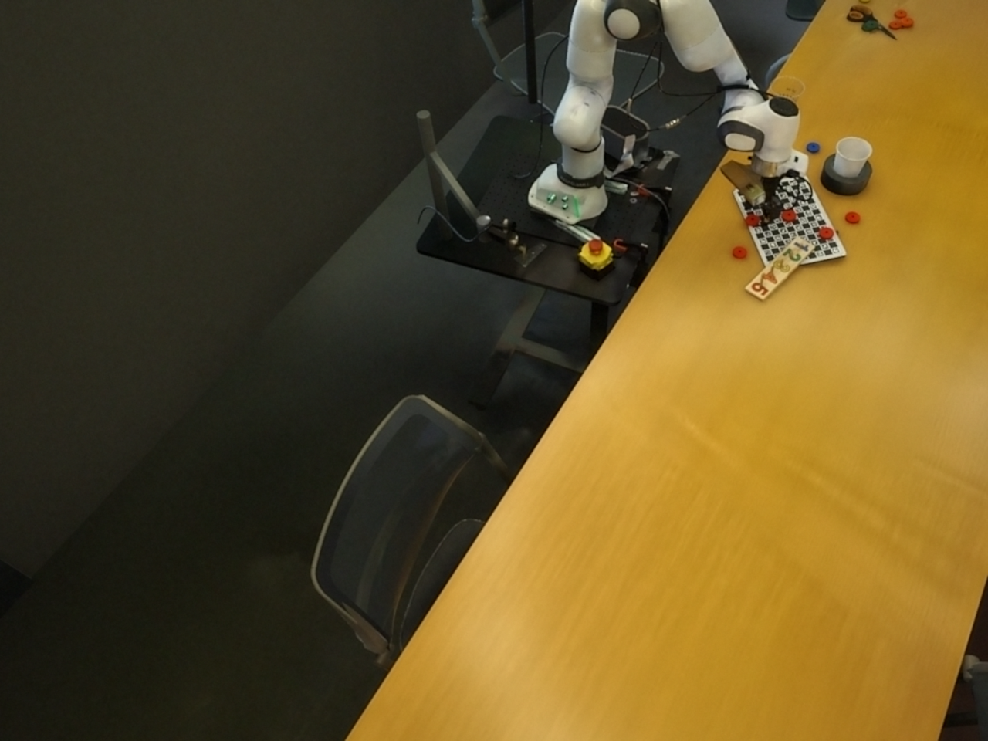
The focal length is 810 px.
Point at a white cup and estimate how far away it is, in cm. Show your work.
Pixel: (846, 149)
Edges: (850, 177), (856, 137)
Size in the image = √((856 − 850)² + (177 − 137)²) = 40 px
Physical size ≈ 10.5 cm
Distance from the camera = focal length × physical size ÷ size in the image = 810 × 10.5 ÷ 40 = 212.6 cm
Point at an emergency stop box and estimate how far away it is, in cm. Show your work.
Pixel: (597, 259)
Edges: (580, 271), (609, 247)
Size in the image = √((609 − 580)² + (271 − 247)²) = 38 px
Physical size ≈ 10.6 cm
Distance from the camera = focal length × physical size ÷ size in the image = 810 × 10.6 ÷ 38 = 225.9 cm
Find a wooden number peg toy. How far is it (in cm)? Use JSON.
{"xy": [781, 271], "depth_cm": 203.8}
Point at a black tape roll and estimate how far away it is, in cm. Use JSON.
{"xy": [845, 184], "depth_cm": 216.1}
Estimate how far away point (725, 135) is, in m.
1.901
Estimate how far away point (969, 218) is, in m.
2.113
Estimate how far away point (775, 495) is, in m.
1.726
